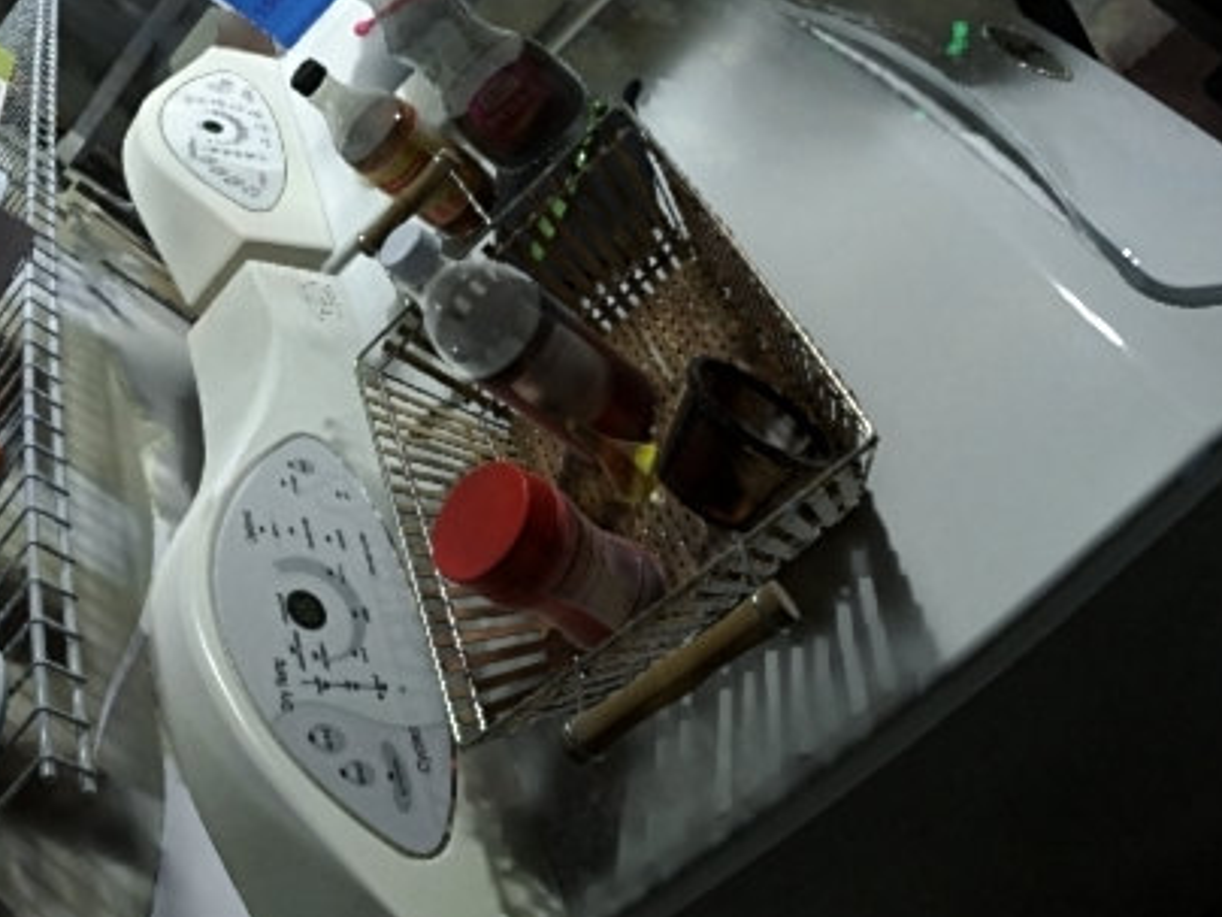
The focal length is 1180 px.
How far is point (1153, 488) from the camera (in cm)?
47.1
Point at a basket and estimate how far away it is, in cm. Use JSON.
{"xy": [618, 718], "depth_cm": 46.8}
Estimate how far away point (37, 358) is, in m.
1.330
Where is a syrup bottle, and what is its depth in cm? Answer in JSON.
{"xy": [455, 52], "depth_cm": 84.8}
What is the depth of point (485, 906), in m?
0.583
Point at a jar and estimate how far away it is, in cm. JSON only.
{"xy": [624, 585], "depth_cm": 61.5}
